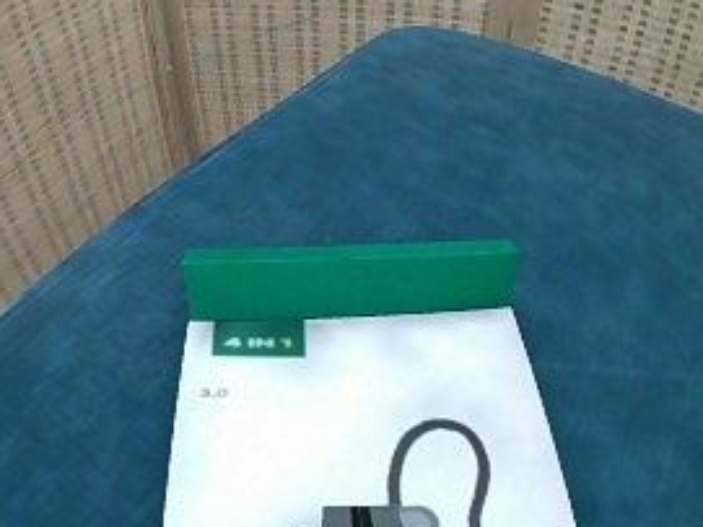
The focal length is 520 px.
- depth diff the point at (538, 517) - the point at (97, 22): -44.5 cm
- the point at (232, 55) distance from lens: 71.5 cm
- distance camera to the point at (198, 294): 16.2 cm
